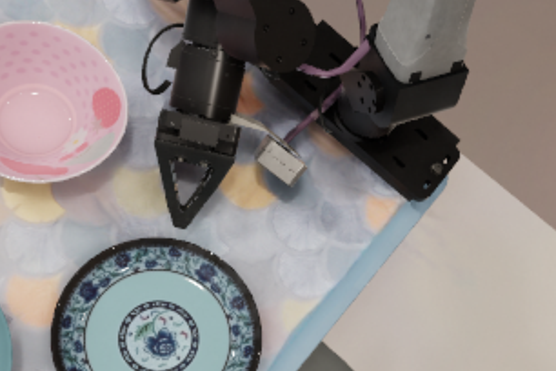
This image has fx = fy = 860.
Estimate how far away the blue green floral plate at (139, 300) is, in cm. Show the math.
Real size ≈ 17.9 cm
Opposite edges: (50, 338), (261, 338)
Size in pixels = 261 - 50 = 211 px
Depth = focal length · real size / size in pixels = 860 · 17.9 / 211 = 73.0 cm
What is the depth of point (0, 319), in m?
0.69
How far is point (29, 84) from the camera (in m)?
0.78
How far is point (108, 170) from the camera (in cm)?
79.5
